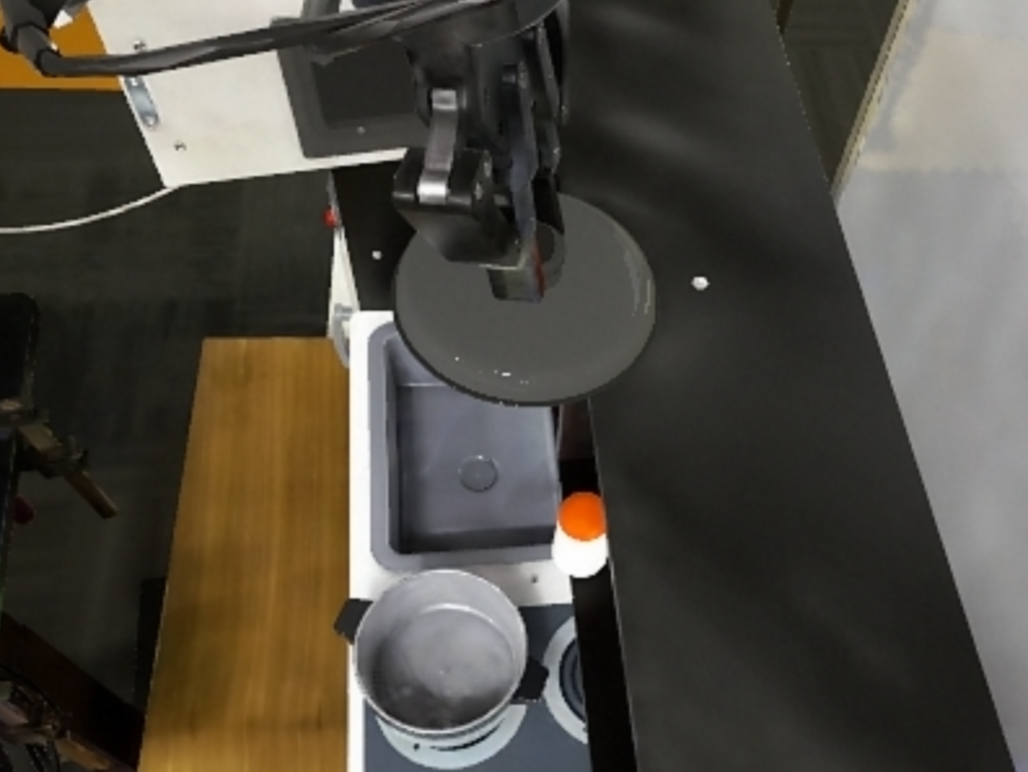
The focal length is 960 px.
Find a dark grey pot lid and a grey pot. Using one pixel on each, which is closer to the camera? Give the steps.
Dark grey pot lid: at (493, 345), depth ≈ 39.8 cm
Grey pot: at (457, 623), depth ≈ 76.2 cm
Comparison: 39.8 < 76.2
Answer: dark grey pot lid
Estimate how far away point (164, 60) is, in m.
0.208
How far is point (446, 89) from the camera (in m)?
0.299
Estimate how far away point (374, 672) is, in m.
0.734
